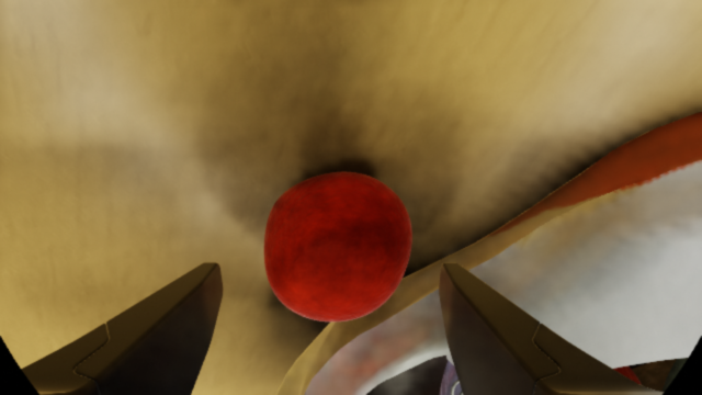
The depth of the red round toy at [361, 222] is 11.2 centimetres.
The depth of the surface at [485, 136] is 13.3 centimetres.
The depth of the surface at [404, 367] is 14.1 centimetres.
The depth of the surface at [446, 100] is 12.4 centimetres.
The depth of the surface at [154, 33] is 11.0 centimetres.
